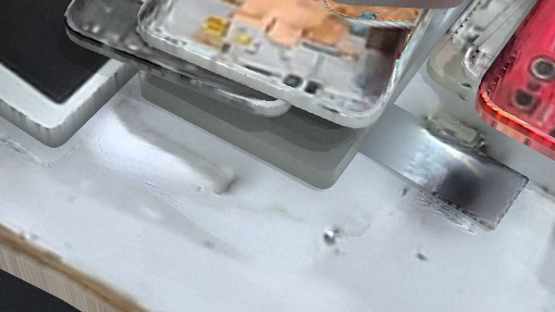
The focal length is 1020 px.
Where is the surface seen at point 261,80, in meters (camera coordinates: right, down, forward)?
(-0.004, -0.021, 0.286)

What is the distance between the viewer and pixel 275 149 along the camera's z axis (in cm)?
30.7

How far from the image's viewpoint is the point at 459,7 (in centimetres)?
34.9

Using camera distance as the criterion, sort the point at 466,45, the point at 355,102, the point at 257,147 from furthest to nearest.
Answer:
the point at 466,45, the point at 257,147, the point at 355,102

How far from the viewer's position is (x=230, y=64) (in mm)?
288

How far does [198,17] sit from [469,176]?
0.097m

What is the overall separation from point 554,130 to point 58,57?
0.507ft

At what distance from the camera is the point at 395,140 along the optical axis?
0.323 meters

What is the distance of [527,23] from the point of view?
12.27 inches

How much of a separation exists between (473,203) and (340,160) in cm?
4.4

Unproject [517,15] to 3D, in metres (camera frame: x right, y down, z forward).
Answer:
(0.077, -0.045, 0.325)

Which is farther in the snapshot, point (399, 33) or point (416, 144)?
point (416, 144)

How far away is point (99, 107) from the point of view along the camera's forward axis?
12.73 inches

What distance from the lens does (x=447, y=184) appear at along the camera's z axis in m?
0.314

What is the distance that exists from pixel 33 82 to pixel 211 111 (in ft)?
0.186

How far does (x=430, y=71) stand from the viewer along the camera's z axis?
13.13 inches

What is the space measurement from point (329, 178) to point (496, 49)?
2.65 inches

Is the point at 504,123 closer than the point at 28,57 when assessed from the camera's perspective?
Yes

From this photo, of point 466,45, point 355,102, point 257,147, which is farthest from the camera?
point 466,45

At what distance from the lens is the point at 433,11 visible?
0.307 m

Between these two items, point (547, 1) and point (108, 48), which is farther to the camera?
point (547, 1)

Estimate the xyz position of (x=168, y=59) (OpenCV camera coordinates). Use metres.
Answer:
(-0.032, -0.028, 0.297)

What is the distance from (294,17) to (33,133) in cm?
8.8
